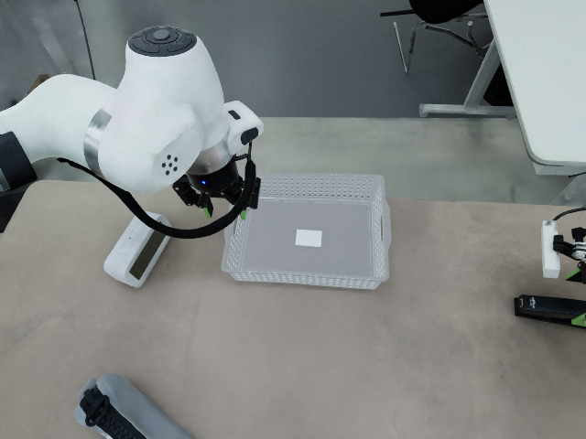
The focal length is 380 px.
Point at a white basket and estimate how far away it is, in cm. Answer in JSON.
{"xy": [279, 254], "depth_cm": 73.5}
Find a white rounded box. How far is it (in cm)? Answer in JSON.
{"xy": [137, 259], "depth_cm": 68.4}
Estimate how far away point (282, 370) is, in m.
0.629
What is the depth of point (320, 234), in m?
0.752
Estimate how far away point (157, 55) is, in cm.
36.6
